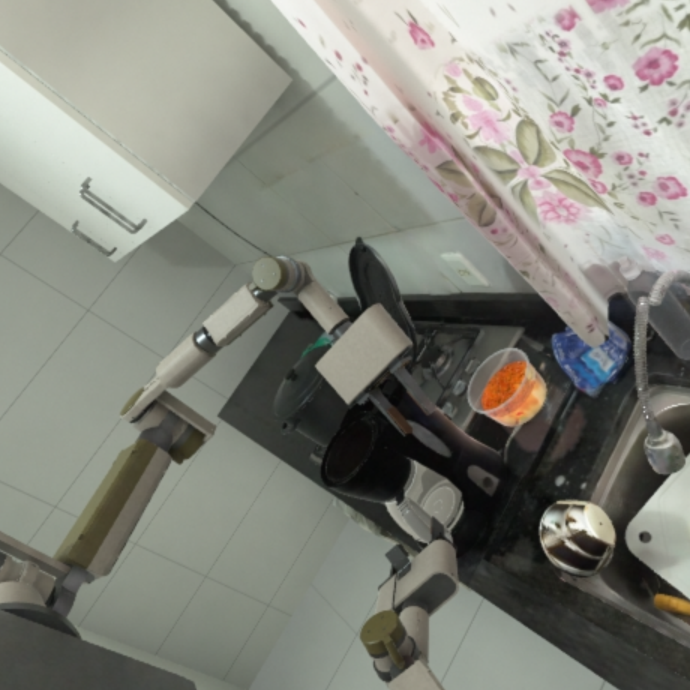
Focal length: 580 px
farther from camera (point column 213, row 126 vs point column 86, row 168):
point column 86, row 168
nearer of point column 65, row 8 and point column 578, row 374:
point column 65, row 8
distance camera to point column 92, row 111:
944 mm
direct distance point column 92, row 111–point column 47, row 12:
147 mm
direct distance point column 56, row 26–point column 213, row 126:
255 mm
